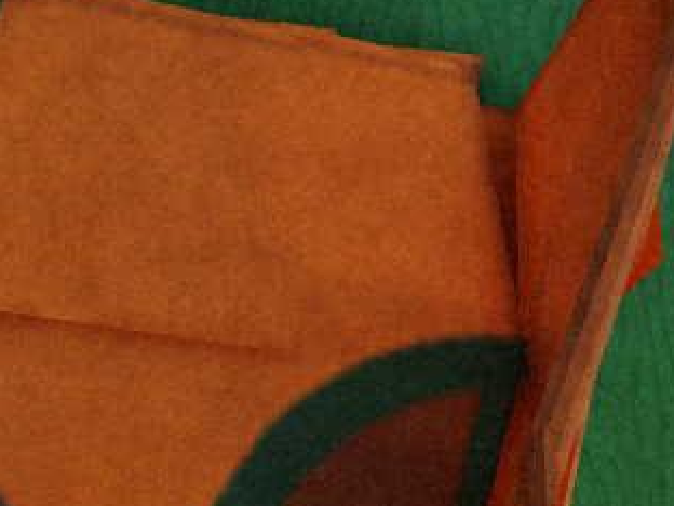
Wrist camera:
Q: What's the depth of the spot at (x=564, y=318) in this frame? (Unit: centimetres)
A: 25.1 cm.
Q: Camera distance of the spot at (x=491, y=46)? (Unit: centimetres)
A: 33.1 cm.
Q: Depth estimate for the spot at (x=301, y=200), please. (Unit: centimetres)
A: 27.9 cm.
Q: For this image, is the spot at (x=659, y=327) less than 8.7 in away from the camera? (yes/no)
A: No.
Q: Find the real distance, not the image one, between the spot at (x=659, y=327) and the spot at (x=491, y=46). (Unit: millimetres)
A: 100 mm.
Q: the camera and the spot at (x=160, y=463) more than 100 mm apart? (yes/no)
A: Yes.
